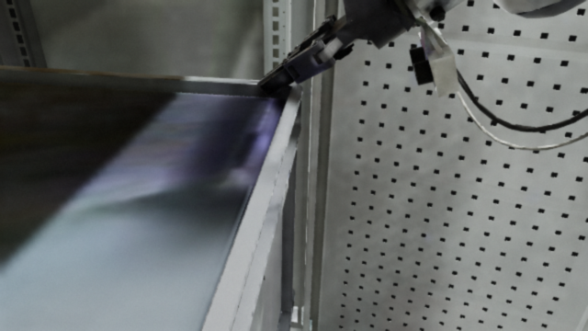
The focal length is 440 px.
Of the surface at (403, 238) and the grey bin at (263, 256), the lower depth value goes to the grey bin at (263, 256).
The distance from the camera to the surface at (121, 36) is 90 centimetres.
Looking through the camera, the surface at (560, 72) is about 69 centimetres away.
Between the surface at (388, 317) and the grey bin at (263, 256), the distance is 85 centimetres.
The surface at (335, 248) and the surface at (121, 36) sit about 65 centimetres from each other.
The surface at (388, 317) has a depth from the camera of 106 centimetres.
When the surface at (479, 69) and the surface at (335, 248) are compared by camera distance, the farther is the surface at (335, 248).
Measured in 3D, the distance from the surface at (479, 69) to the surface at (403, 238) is 38 centimetres.
